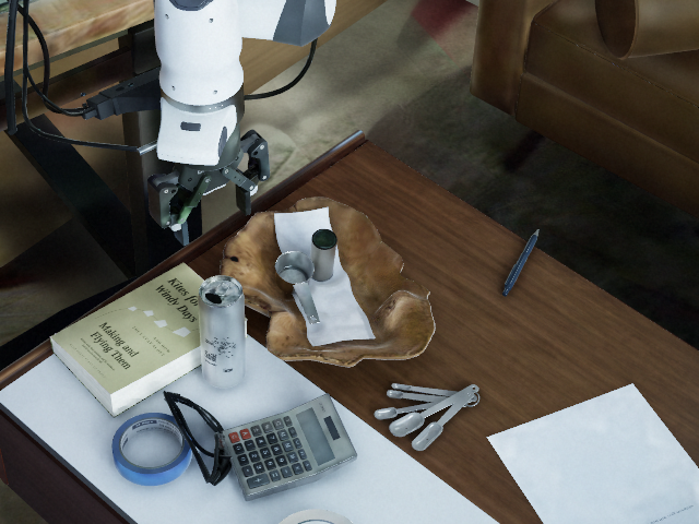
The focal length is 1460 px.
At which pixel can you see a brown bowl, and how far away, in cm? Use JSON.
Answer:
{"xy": [286, 335], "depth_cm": 185.8}

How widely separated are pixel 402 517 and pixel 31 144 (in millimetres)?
1203

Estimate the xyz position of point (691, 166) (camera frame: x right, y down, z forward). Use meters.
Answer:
(0.551, -0.154, 2.355)

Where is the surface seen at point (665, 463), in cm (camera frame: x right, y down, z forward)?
(38.6, 24.6, 178.7)

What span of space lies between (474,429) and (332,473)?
18.9 centimetres

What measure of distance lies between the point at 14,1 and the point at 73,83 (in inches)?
11.67

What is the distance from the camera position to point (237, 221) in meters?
2.050

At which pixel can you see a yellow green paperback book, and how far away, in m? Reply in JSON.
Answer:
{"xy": [142, 360], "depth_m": 1.822}

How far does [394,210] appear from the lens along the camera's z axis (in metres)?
2.088

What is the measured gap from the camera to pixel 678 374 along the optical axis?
1.889 meters

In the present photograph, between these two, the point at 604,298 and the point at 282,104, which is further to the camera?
the point at 282,104

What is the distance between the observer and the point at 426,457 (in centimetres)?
178.2

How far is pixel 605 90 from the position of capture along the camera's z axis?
2.385 metres

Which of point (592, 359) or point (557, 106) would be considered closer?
point (592, 359)

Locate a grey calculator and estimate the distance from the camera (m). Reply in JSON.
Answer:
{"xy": [296, 459], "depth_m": 1.754}

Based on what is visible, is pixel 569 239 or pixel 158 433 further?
pixel 569 239

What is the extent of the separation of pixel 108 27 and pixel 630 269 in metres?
1.106

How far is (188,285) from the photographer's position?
1.926m

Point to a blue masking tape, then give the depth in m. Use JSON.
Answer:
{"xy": [134, 472], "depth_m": 1.723}

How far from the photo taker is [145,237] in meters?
2.228

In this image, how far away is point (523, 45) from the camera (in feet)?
8.074
